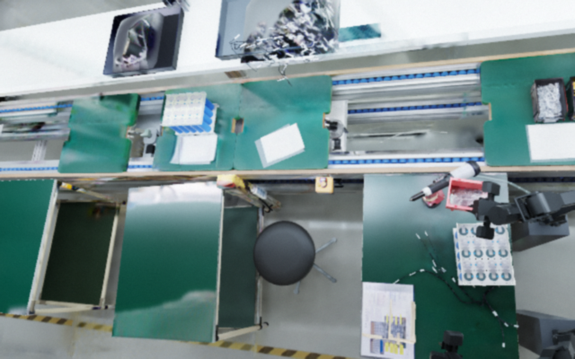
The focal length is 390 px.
Input: Find the distance between the red bin at column 464, row 183 and the white paper sheet at column 266, row 146. Answer in a sentence.
Output: In the real scene, the red bin at column 464, row 183 and the white paper sheet at column 266, row 146 are separated by 97 centimeters, point to point.
Input: Compute the depth of the work instruction sheet at column 381, row 351 in camera coordinates. Answer in a sentence.
Output: Along the camera's viewing axis, the work instruction sheet at column 381, row 351 is 162 centimeters out.
Input: Say which is nearer to the lens: the red bin at column 464, row 183 or the green conveyor pallet at column 504, row 101. Answer in a sentence.
Output: In the depth comparison of the red bin at column 464, row 183 and the green conveyor pallet at column 504, row 101, the closer one is the red bin.
Input: Which has the larger depth value, the spot at column 414, row 161 or the spot at column 272, row 5? Answer in a sentence.
Output: Seen from the camera, of the spot at column 414, row 161 and the spot at column 272, row 5 the further one is the spot at column 414, row 161.
Input: Estimate the real-world distance between the green conveyor pallet at column 504, row 101 and the work instruction sheet at column 381, row 351. Answer in a sentence.
Output: From the green conveyor pallet at column 504, row 101 to the work instruction sheet at column 381, row 351 it is 119 centimeters.
Input: Which one is farther, camera-wise: the spot at column 518, row 81 or the spot at column 138, row 336? Answer in a sentence.
Output: In terms of distance to the camera, between the spot at column 518, row 81 and the spot at column 138, row 336 the larger belongs to the spot at column 138, row 336.
